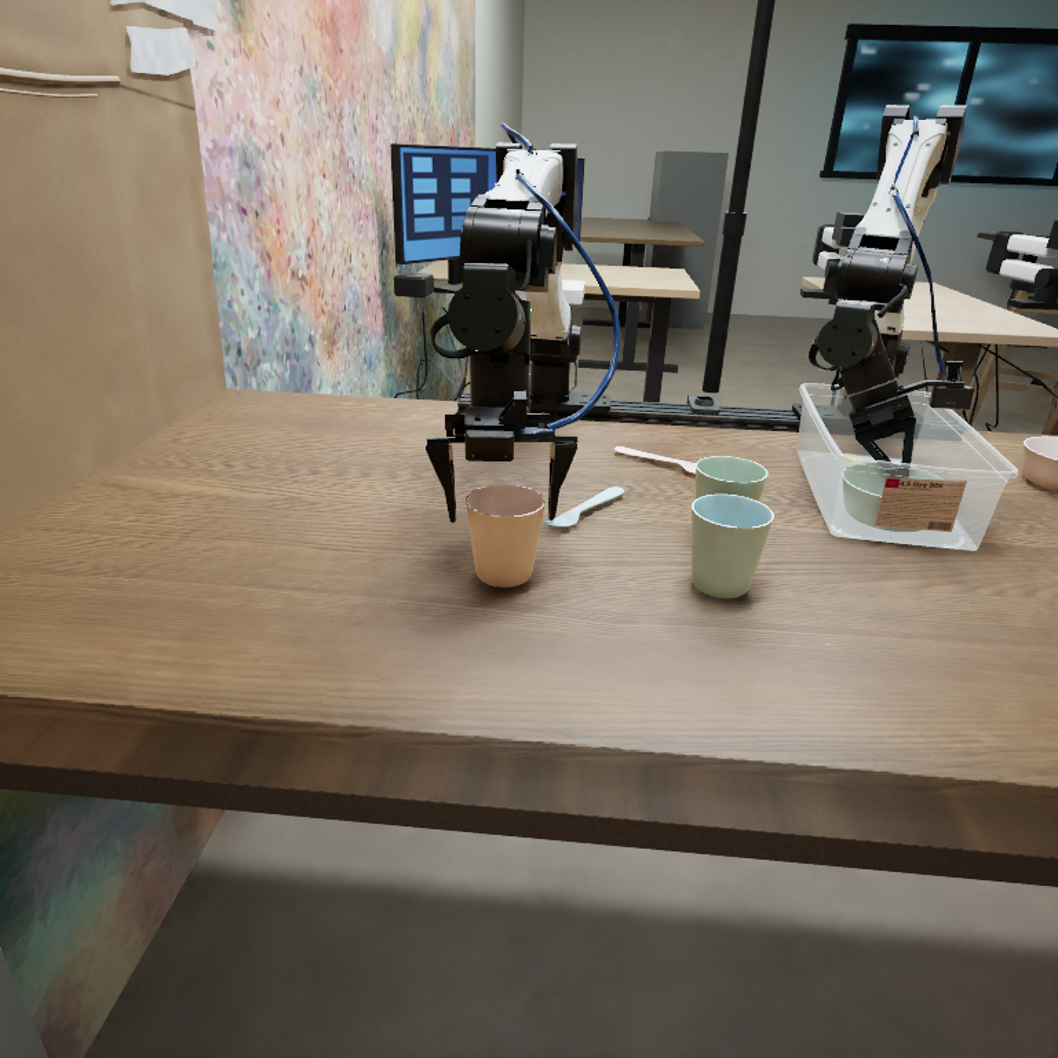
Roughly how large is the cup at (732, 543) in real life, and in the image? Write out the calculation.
Real size ≈ 10.3 cm
Edges: (732, 494), (732, 597)
Apparent size = 597 - 494 = 103 px
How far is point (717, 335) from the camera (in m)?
1.160
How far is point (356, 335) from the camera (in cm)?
204.0
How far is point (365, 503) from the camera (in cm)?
89.9
